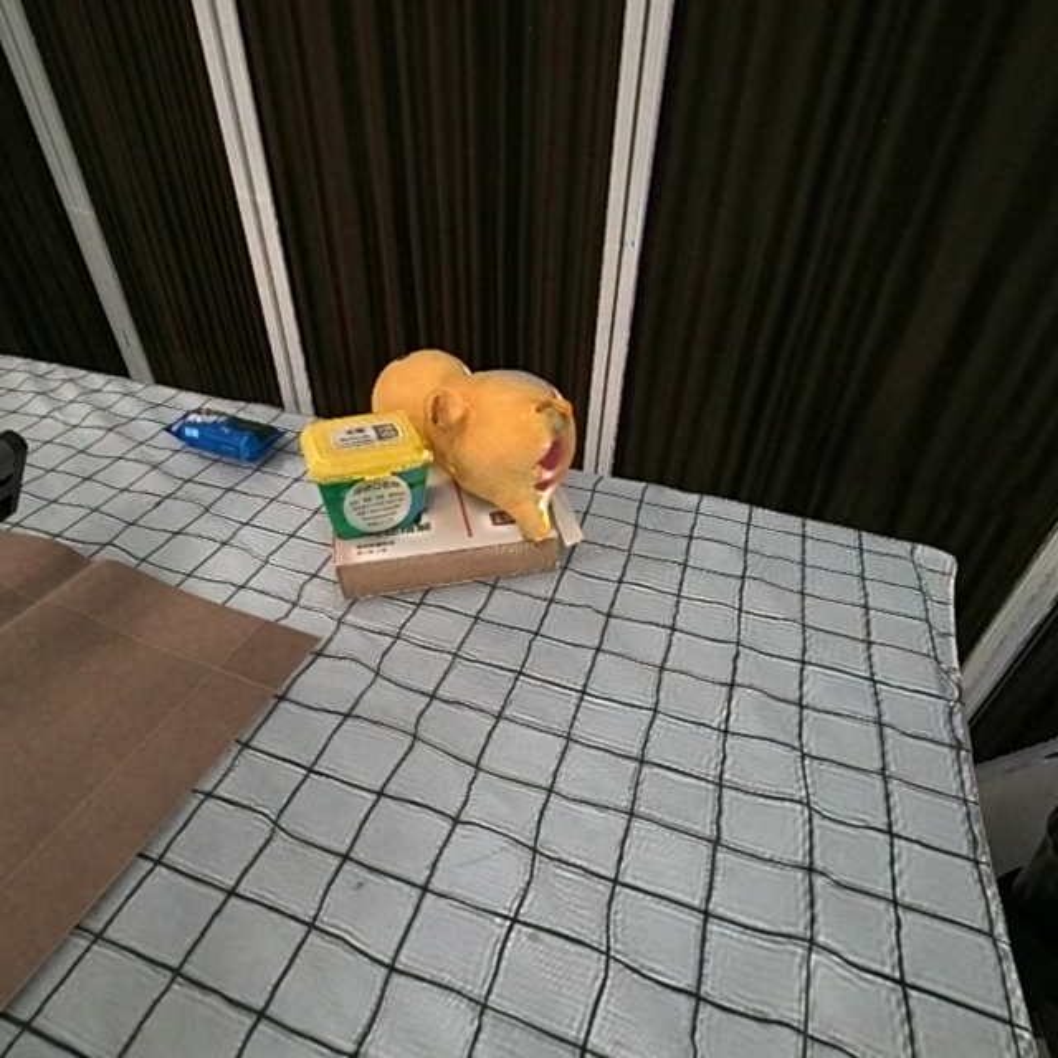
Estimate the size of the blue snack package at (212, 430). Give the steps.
True size ≈ 10.6 cm
Endpoints: (176, 421), (272, 447)
Size in pixels = sqrt((272 - 176)^2 + (447 - 421)^2) = 99 px
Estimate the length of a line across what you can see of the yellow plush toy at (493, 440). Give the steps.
True size ≈ 10.3 cm
Endpoints: (459, 483), (543, 380)
Size in pixels = sqrt((543 - 459)^2 + (483 - 380)^2) = 133 px
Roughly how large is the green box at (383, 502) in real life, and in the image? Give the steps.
True size ≈ 7.3 cm
Endpoints: (327, 512), (424, 496)
Size in pixels = sqrt((424 - 327)^2 + (512 - 496)^2) = 98 px
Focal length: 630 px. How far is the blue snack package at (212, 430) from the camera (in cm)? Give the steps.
Depth = focal length * true size / size in pixels = 630 * 10.6 / 99 = 67.5 cm
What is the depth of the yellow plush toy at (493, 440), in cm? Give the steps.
Depth = focal length * true size / size in pixels = 630 * 10.3 / 133 = 48.8 cm
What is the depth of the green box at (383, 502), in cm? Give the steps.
Depth = focal length * true size / size in pixels = 630 * 7.3 / 98 = 46.9 cm
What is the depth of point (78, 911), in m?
0.317
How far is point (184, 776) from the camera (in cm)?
37.5
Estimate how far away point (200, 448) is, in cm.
65.0
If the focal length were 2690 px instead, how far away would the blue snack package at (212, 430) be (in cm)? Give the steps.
Depth = focal length * true size / size in pixels = 2690 * 10.6 / 99 = 288.0 cm
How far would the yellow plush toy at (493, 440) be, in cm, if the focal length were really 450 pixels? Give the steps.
Depth = focal length * true size / size in pixels = 450 * 10.3 / 133 = 34.8 cm
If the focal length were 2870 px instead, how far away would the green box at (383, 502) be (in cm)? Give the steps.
Depth = focal length * true size / size in pixels = 2870 * 7.3 / 98 = 213.8 cm
